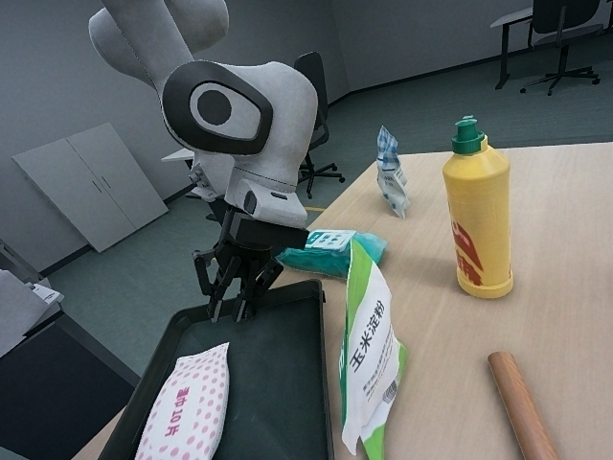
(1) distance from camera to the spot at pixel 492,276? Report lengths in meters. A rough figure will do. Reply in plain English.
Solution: It's roughly 0.34 m from the lens.
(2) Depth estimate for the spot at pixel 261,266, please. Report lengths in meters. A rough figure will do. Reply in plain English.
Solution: Looks like 0.40 m.
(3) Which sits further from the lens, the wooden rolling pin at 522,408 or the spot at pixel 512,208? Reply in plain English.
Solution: The spot at pixel 512,208, I'd say.
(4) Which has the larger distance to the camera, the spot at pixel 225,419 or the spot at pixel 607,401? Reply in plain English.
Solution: The spot at pixel 225,419 is the more distant one.
